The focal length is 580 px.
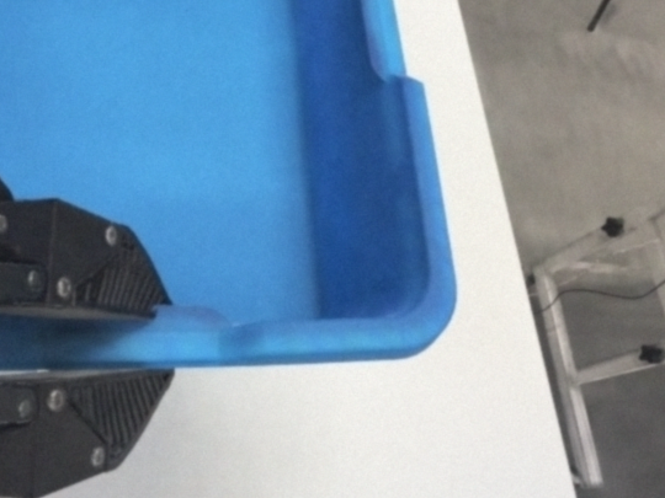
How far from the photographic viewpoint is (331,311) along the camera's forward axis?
0.26 m

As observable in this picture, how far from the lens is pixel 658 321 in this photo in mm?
1585

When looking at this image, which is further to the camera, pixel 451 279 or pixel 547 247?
pixel 547 247

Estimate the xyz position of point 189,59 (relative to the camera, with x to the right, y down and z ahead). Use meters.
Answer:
(-0.074, -0.098, 0.299)

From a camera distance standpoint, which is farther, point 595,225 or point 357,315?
point 595,225

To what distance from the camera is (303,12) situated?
0.32 metres

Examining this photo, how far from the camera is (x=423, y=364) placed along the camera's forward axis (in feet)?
1.31

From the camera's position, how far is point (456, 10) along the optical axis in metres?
0.56

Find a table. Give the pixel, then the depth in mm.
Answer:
(559, 351), 1290 mm

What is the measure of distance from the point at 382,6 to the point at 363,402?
0.24 meters

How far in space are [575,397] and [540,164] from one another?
2.311 ft

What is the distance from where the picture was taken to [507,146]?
1638 mm

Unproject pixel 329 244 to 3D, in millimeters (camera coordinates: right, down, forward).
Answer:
(-1, -2, 269)

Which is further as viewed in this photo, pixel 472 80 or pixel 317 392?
pixel 472 80

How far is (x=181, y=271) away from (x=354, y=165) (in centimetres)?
9.0

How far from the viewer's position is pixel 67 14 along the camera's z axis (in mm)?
283

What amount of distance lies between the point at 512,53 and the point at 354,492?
5.710 ft

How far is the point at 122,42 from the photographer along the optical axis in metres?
0.29
